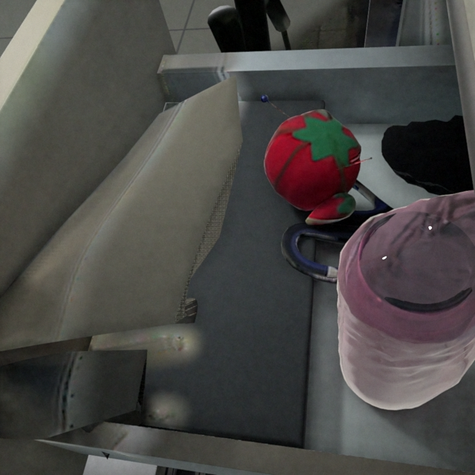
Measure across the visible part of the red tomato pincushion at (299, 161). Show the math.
Actual size: about 4.5 cm
Edges: (273, 187), (340, 122)
Size in pixels = sqrt((340 - 273)^2 + (187 - 122)^2) = 93 px
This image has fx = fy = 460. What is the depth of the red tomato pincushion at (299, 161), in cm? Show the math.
Depth = focal length * actual size / size in pixels = 460 * 4.5 / 93 = 22.3 cm
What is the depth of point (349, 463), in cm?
16.4
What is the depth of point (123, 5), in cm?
25.0
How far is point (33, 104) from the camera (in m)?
0.182
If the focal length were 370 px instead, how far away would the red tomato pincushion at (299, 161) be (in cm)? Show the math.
Depth = focal length * actual size / size in pixels = 370 * 4.5 / 93 = 17.9 cm
